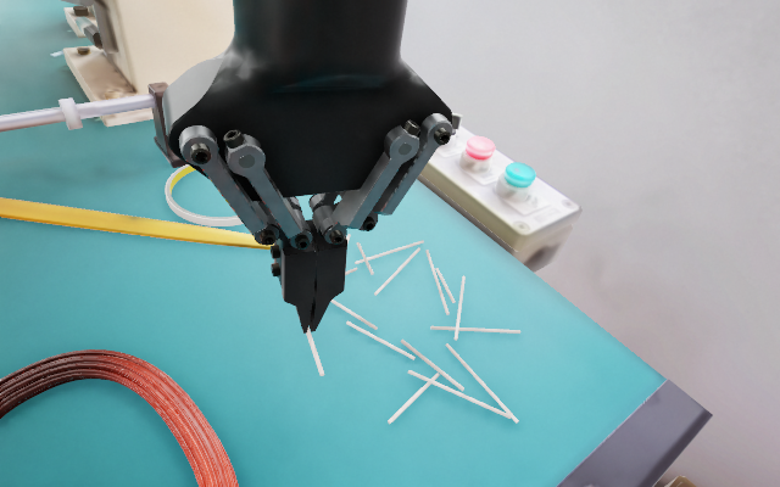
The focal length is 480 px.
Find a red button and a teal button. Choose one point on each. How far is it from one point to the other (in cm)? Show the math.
Red button: pixel (483, 149), depth ≈ 39.2 cm
Teal button: pixel (517, 174), depth ≈ 36.9 cm
Gap in the image plane ≈ 3.2 cm
Depth gap = 39.2 - 36.9 = 2.3 cm
Distance = √(gap in the image plane² + depth gap²) = √(3.2² + 2.3²) = 3.9 cm
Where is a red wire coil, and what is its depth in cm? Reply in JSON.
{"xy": [212, 454], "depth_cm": 21.2}
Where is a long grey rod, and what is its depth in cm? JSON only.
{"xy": [31, 118], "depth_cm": 31.6}
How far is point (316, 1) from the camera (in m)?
0.116
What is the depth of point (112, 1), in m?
0.378
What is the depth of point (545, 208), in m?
0.380
